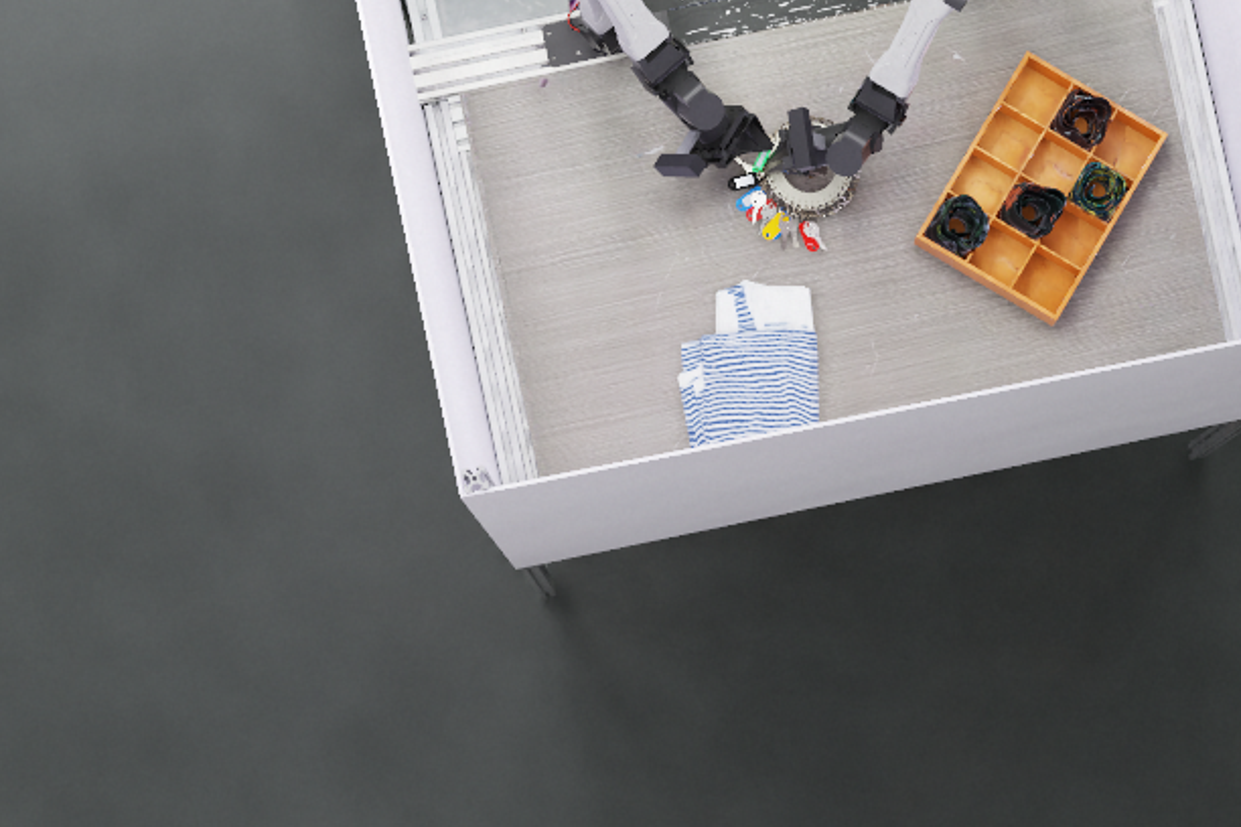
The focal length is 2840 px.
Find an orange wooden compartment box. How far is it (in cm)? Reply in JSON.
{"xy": [1041, 280], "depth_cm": 448.0}
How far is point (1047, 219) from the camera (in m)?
4.43
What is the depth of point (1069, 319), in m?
4.48
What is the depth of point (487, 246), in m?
4.51
